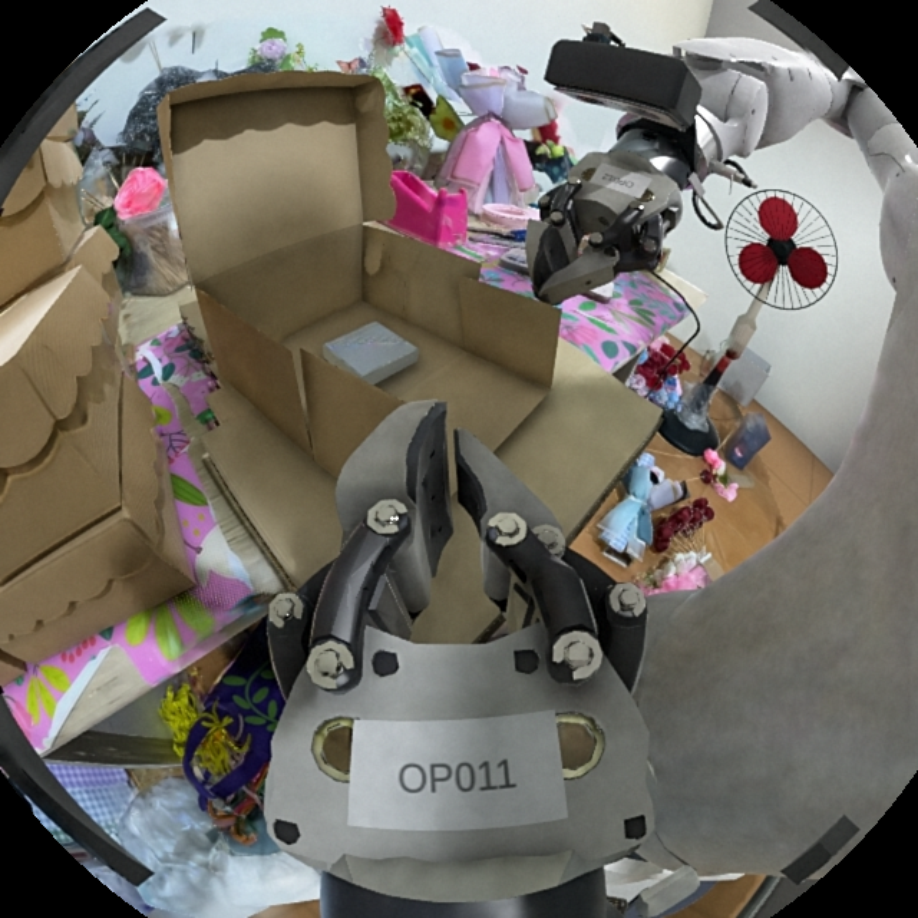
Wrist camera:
Tell me which way, left or right, the TCP should go for the surface at (290, 86). Answer: Left
Tell me which way, left or right, the TCP should go for the surface at (82, 270). Answer: Left
Tell me which way, left or right, the TCP should go for the surface at (484, 395). Answer: Right
If we only count the gripper's forward direction, how far is the surface at (484, 395) from the fingertips? Measure in cm. Answer: 9.7 cm
Along the tool's pointing axis, how far past the tip is the surface at (290, 86)? Measure in cm. Answer: 17.5 cm
